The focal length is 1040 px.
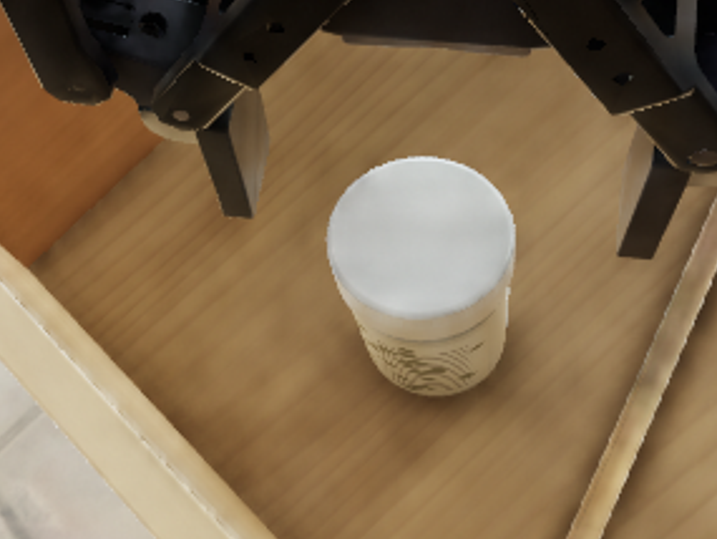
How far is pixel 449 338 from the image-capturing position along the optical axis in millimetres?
245

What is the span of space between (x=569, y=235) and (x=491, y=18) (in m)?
0.16

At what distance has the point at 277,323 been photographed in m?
0.31

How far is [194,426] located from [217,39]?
0.16 metres

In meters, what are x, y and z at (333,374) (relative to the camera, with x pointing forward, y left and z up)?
(0.304, 0.008, -0.031)

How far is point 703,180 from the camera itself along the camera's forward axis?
198mm

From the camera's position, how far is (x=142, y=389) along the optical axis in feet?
1.01

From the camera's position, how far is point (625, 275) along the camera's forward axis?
0.31 metres

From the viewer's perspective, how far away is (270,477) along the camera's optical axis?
295 millimetres

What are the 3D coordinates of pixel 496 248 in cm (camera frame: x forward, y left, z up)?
(22.9, -2.9, 0.4)

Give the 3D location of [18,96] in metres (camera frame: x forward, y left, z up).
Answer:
(0.268, 0.089, 0.045)

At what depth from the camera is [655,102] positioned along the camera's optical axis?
0.17 metres

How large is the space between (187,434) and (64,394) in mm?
108

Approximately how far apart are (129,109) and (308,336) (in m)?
0.09

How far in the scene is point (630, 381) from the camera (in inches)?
11.68

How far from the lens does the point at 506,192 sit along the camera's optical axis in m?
0.32
